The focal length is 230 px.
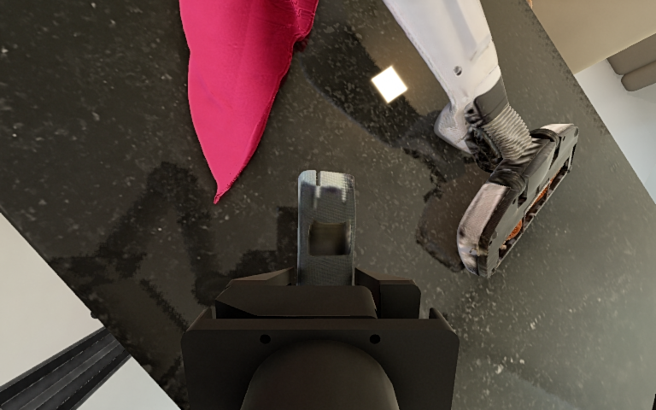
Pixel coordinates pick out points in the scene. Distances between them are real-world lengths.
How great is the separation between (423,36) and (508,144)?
6.79 inches

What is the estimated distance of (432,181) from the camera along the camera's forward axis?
343 mm

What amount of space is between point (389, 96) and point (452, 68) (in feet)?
0.314

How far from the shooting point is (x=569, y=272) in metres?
0.402

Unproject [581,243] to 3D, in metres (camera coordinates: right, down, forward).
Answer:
(0.455, 0.070, 0.421)

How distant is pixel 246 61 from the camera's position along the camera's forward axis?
0.900ft

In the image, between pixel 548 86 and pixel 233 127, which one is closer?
pixel 233 127

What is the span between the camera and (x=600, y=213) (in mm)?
449

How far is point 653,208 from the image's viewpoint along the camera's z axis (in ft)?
1.652

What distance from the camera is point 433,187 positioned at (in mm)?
342

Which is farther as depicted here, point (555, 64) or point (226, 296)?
point (555, 64)

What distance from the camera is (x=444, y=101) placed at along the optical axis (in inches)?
14.57

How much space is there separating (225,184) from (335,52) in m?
0.234

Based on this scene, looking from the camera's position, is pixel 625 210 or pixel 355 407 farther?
pixel 625 210

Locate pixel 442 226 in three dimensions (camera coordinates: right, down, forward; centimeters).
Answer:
(16.6, 3.1, 33.8)

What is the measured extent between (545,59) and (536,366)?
554 millimetres

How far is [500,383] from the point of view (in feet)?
1.086
